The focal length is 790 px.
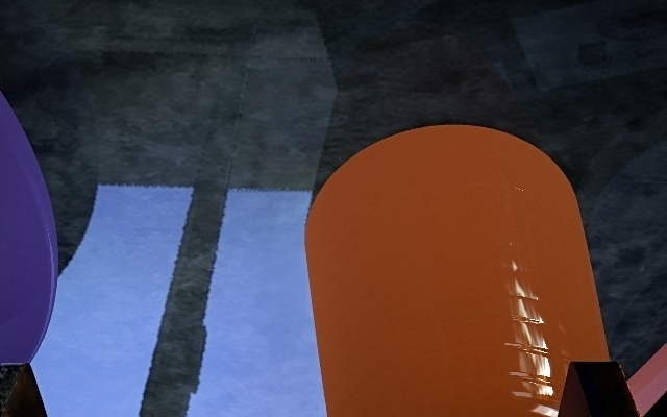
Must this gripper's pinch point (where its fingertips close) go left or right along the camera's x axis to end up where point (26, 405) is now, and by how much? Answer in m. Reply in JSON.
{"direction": "left", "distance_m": 0.039}

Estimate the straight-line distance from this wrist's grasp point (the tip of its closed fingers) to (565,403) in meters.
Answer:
0.042

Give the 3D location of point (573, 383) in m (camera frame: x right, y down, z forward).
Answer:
(0.035, 0.025, 0.114)

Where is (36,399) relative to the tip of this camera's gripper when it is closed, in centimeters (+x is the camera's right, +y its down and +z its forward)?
(-3.9, 0.5, -1.2)

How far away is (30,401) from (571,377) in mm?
79

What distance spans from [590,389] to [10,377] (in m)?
0.081

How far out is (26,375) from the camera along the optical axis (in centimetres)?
11.4

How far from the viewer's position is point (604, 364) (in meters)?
0.114

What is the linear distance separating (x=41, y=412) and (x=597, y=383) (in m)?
0.082

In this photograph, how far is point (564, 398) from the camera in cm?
11.9

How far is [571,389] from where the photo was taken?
115 millimetres

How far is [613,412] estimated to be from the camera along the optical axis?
107mm

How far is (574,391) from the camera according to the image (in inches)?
4.48

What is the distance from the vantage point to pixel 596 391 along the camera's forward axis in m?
0.110

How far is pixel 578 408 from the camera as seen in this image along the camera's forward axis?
0.112 metres

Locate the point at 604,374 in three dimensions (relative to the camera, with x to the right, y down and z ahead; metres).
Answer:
(0.038, 0.024, 0.112)

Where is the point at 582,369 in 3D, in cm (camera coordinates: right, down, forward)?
(3.5, 2.3, 11.3)

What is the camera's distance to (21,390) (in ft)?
0.369

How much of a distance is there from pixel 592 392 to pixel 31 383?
0.080 meters

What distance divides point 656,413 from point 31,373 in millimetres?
219
